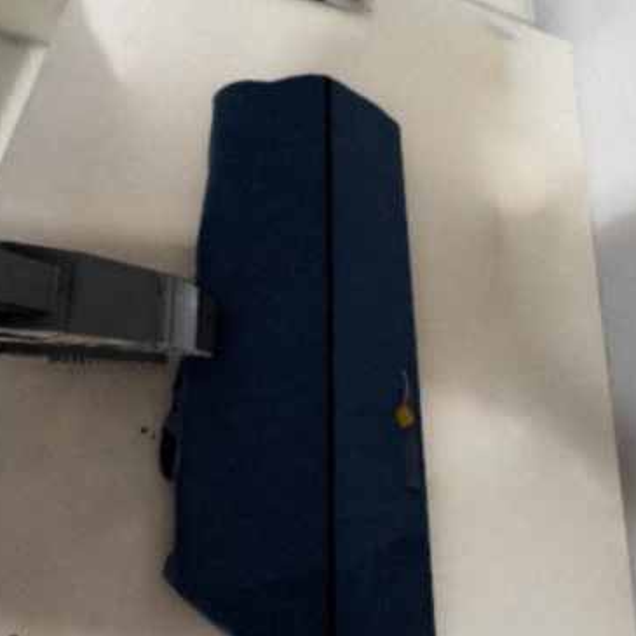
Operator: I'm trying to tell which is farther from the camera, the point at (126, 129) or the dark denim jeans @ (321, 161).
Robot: The point at (126, 129).
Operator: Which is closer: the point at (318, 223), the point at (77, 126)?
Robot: The point at (318, 223).
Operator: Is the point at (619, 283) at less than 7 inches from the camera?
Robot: No.
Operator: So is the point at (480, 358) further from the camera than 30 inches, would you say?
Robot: No.
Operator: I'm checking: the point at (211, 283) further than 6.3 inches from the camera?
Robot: Yes.
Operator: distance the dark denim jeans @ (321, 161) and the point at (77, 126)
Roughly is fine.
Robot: Approx. 6 inches.
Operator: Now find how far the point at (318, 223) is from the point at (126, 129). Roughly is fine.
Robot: Approx. 6 inches.
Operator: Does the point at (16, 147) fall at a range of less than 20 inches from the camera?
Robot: Yes.
